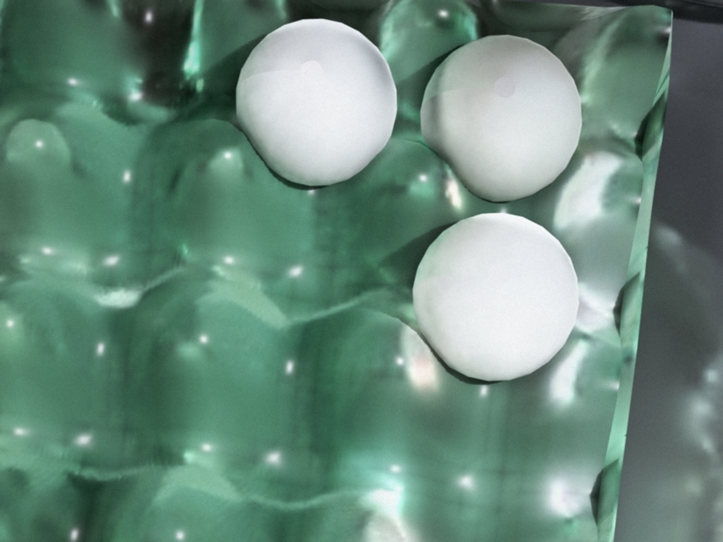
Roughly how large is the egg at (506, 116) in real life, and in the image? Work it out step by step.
Actual span ≈ 4.2 cm
Edge pixels: (449, 54), (559, 174)
Span in the image = √((559 - 449)² + (174 - 54)²) = 163 px
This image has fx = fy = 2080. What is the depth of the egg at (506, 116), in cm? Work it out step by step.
Depth = focal length × actual span / span in the image = 2080 × 4.2 / 163 = 53.6 cm
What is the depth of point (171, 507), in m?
0.516
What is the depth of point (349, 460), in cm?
54.4
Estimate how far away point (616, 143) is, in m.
0.558
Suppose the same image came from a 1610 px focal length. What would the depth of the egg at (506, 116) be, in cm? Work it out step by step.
Depth = focal length × actual span / span in the image = 1610 × 4.2 / 163 = 41.5 cm
